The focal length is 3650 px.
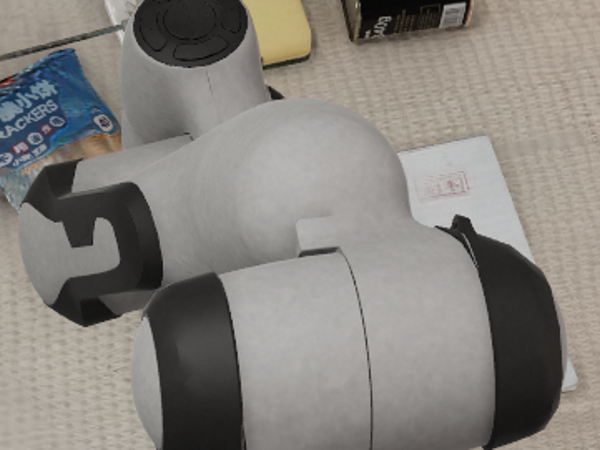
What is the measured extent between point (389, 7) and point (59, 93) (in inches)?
9.88

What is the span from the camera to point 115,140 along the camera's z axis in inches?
102.74

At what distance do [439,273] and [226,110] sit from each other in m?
0.39

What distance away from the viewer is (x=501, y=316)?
1801 mm

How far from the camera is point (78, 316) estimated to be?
7.145ft

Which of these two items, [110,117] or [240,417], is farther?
[110,117]

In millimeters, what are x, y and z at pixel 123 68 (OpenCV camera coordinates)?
(-107, -95, 2216)

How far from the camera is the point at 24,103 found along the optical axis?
2608mm

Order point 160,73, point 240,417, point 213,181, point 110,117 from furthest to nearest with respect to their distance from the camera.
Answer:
point 110,117 → point 160,73 → point 213,181 → point 240,417

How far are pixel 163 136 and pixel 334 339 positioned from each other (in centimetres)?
47.1

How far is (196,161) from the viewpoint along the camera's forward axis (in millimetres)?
1966

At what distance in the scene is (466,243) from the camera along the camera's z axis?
183.7cm

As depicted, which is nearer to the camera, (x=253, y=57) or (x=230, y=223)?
(x=230, y=223)

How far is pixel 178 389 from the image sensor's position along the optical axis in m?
1.78

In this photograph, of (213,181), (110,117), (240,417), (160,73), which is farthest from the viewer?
(110,117)

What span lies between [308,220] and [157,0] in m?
0.38

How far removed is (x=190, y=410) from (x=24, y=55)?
80.8 cm

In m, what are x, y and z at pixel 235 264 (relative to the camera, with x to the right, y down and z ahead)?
(-0.034, 0.021, 1.908)

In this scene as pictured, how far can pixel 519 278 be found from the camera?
1.82 meters

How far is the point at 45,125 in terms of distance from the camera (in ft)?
8.52

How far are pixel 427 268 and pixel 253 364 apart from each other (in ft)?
0.34

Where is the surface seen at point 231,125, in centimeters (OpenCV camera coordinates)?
(-3.6, -5.3, 193.6)

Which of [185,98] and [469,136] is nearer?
[185,98]
